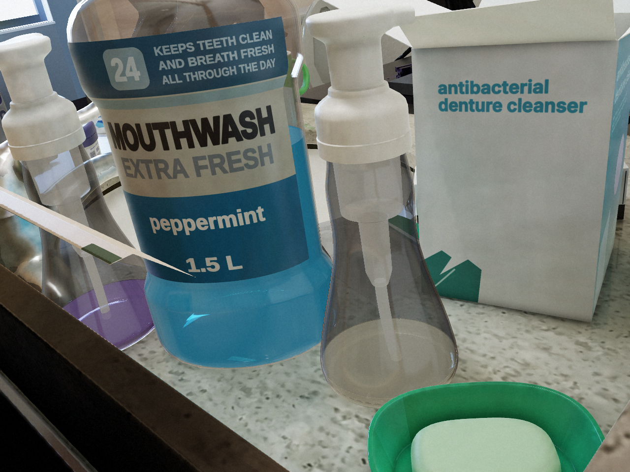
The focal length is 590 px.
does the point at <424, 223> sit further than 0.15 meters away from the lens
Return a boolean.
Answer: True
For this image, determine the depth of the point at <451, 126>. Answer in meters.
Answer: 0.332 meters
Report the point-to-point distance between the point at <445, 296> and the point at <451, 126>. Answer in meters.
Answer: 0.113 meters
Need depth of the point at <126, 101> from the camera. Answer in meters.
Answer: 0.281 meters
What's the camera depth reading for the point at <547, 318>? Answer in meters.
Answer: 0.350 meters
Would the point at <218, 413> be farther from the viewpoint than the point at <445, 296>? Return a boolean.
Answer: False
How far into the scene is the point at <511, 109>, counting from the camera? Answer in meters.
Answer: 0.312 meters
